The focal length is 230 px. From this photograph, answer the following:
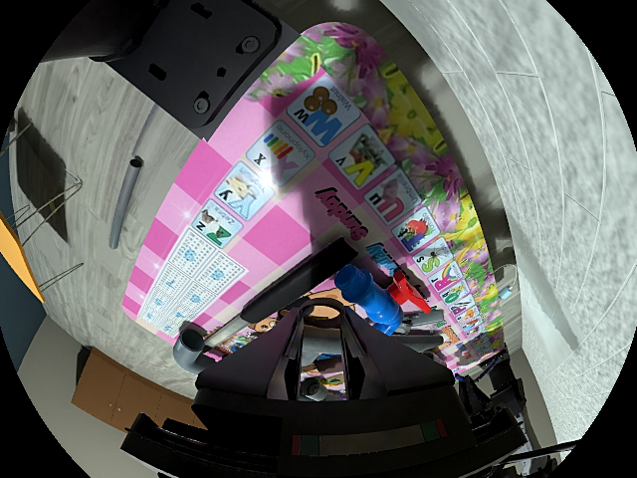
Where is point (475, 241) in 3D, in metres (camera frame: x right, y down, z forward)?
(0.131, 0.002, 0.159)

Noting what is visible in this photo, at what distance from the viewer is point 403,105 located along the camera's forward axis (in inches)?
4.06

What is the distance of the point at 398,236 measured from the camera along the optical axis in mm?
155

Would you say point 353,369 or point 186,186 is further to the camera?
point 186,186

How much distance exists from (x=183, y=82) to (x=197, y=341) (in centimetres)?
26.6

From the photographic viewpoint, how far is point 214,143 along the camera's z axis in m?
0.114

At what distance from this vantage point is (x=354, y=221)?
147mm

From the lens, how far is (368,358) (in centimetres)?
6.5

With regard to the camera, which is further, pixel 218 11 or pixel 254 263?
pixel 254 263

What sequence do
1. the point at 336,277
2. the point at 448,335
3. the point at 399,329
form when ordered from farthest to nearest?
1. the point at 448,335
2. the point at 399,329
3. the point at 336,277

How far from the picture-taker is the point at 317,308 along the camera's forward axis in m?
0.201

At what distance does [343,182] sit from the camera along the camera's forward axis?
131 mm

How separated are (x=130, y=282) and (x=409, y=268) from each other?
0.279m

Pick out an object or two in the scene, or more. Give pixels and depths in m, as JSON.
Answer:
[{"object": "hacksaw blade", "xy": [261, 311], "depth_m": 0.186}, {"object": "gray coupling", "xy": [321, 394], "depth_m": 0.301}, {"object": "blue tap", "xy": [374, 299], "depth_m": 0.159}, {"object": "gray pipe assembly", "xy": [187, 340], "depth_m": 0.233}]

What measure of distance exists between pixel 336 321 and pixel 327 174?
85 mm

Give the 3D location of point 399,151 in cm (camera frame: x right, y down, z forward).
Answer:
(4.7, -5.0, 11.9)

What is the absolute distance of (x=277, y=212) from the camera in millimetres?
142
